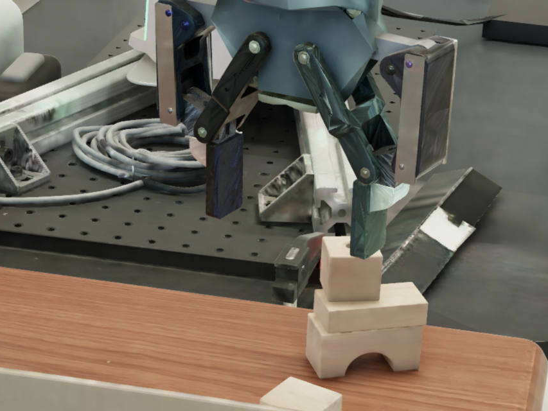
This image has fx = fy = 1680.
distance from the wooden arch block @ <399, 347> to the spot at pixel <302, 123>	42 centimeters
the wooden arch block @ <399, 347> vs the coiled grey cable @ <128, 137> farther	The coiled grey cable
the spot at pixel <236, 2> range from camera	75 centimeters
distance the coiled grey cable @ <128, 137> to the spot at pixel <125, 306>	35 centimeters
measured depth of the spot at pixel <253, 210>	128 centimeters
